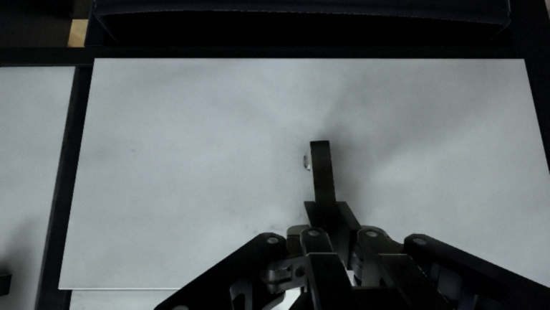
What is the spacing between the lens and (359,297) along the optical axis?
0.293 ft

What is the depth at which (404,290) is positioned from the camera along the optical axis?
0.269ft

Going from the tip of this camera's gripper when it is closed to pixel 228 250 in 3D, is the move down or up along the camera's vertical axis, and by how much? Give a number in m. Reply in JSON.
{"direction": "down", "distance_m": 0.025}

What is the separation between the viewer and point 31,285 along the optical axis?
0.189 meters

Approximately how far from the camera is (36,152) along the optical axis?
0.210 metres

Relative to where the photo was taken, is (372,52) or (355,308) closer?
(355,308)

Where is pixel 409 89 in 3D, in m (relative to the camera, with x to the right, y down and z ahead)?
(0.100, -0.049, 0.208)

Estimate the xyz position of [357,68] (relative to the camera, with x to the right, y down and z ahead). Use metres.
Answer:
(0.062, -0.065, 0.212)

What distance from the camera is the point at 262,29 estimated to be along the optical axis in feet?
2.055

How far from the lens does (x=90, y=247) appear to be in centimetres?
18.3

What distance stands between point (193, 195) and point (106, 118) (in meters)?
0.086

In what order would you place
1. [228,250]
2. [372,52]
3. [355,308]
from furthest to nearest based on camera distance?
[372,52]
[228,250]
[355,308]

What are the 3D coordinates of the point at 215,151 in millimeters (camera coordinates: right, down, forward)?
(-42, -2, 197)

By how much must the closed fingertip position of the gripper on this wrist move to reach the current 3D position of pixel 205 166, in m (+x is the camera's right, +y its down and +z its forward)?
(-0.078, -0.030, 0.026)

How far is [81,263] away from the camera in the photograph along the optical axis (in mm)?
180

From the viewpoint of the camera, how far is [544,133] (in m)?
0.212

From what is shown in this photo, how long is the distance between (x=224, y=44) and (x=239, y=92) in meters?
0.462

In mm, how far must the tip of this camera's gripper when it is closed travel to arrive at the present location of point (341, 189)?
31

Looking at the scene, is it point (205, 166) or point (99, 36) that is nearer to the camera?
point (205, 166)

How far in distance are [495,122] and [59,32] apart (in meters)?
0.821

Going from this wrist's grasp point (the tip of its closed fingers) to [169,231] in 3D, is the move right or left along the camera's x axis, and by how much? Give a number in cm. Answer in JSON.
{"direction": "left", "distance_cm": 9.9}

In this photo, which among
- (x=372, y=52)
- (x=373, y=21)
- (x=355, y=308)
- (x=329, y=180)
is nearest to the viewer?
(x=355, y=308)

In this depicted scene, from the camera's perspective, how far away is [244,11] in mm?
635

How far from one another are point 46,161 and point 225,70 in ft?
0.489

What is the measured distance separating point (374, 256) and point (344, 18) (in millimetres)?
644

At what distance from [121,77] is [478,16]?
0.274m

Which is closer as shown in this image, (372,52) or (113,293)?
(113,293)
